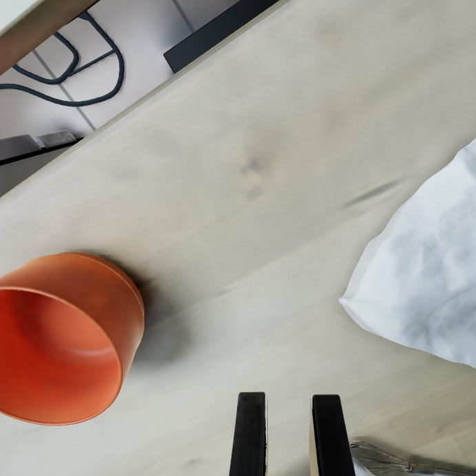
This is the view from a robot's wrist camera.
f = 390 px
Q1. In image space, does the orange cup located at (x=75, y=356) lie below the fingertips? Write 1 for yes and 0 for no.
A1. 0

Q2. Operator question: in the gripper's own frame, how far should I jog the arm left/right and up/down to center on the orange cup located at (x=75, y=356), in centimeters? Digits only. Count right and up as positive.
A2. -11.6, -5.2

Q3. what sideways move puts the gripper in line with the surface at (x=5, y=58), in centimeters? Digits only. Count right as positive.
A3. -16.1

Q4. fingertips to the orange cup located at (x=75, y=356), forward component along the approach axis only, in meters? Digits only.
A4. 0.095

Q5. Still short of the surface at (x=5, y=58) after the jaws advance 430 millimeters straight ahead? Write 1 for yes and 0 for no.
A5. 0

